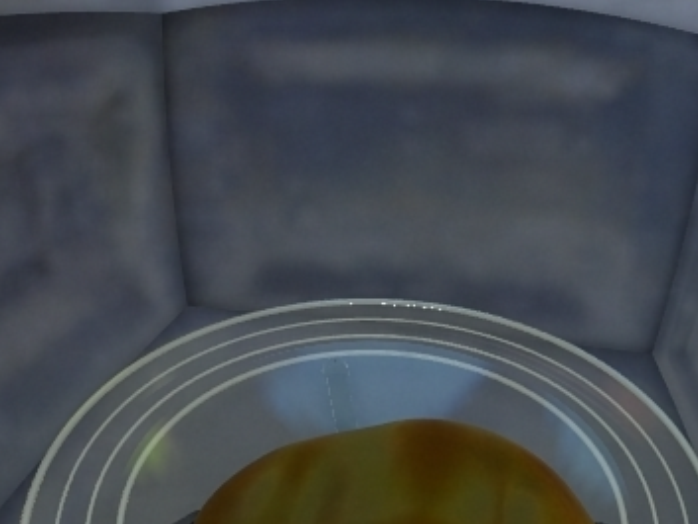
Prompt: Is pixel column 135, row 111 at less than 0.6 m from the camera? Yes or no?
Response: yes

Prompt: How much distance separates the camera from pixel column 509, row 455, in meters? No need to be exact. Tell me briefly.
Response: Roughly 0.08 m.

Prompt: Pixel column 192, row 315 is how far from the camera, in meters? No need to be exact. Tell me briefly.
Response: Depth: 0.30 m.

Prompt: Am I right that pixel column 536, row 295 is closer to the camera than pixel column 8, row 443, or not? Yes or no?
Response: no

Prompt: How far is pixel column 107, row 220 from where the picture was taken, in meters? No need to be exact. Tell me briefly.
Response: I'd say 0.25 m.

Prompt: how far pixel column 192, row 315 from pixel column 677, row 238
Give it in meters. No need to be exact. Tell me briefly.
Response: Close to 0.27 m.

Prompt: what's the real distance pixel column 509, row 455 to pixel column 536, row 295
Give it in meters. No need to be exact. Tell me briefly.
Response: 0.21 m or so.

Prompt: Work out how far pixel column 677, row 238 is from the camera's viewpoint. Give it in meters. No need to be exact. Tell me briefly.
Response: Close to 0.23 m.

